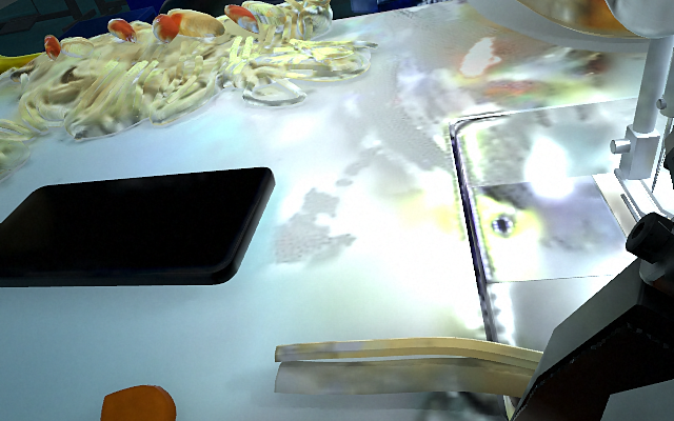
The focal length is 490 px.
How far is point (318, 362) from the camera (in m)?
0.168
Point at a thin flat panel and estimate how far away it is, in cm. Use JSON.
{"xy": [575, 244], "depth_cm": 19.1}
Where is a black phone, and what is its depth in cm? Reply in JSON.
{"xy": [114, 221], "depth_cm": 23.9}
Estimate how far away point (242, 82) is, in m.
0.369
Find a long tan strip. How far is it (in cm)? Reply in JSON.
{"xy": [497, 362], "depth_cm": 15.4}
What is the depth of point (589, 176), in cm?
22.1
